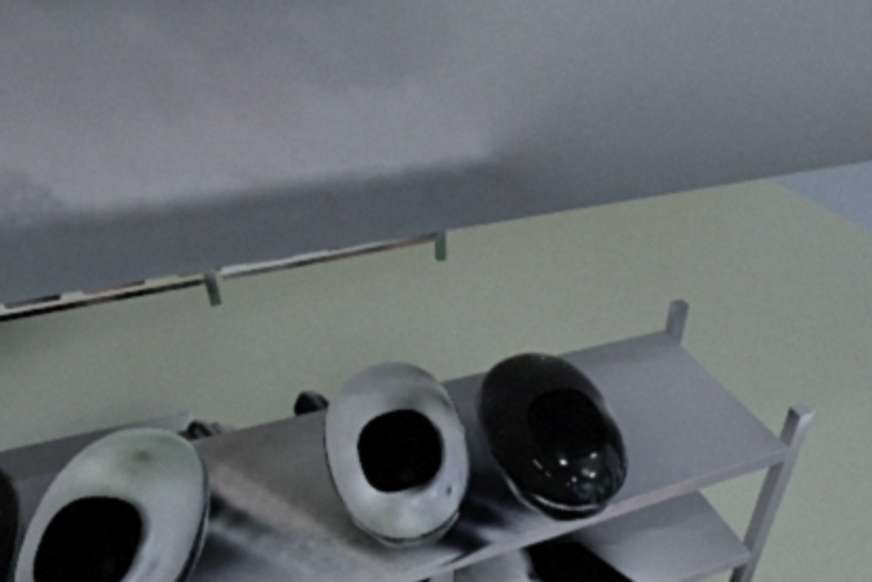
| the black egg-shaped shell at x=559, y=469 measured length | 0.43 meters. |
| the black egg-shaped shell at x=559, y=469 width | 0.30 meters. |
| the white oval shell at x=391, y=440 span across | 0.31 meters. |
